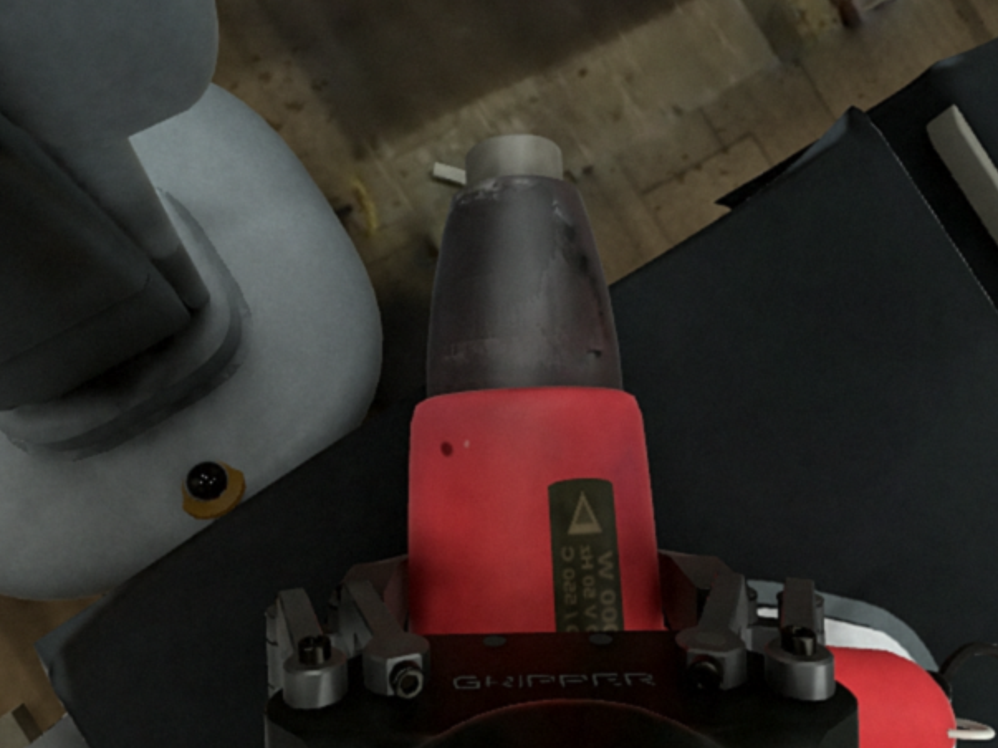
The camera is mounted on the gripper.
> Would you say the heat gun cable at pixel (952, 667) is left or right of the gripper?
right
> if the hand moves 2 cm straight ahead, does it still fall short of the heat gun cable at pixel (952, 667)
Answer yes or no.
yes
> How far is the heat gun cable at pixel (952, 667) from the tool's pointing line, up or down, in the wrist camera image?
down: 5.3 cm
